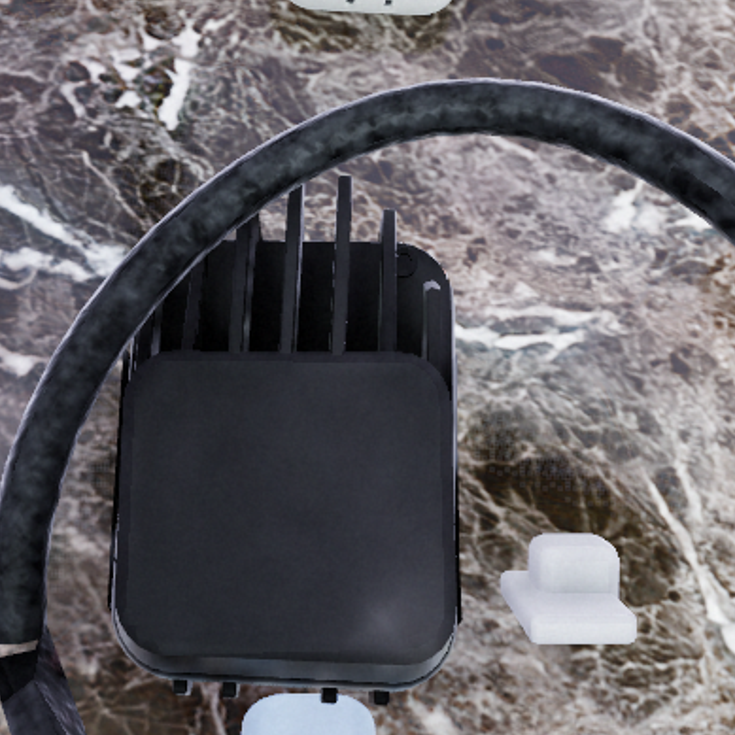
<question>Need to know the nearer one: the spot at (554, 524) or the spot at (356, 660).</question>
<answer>spot at (356, 660)</answer>
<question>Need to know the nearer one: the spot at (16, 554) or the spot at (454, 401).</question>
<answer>spot at (16, 554)</answer>
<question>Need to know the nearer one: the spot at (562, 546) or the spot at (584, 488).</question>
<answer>spot at (562, 546)</answer>
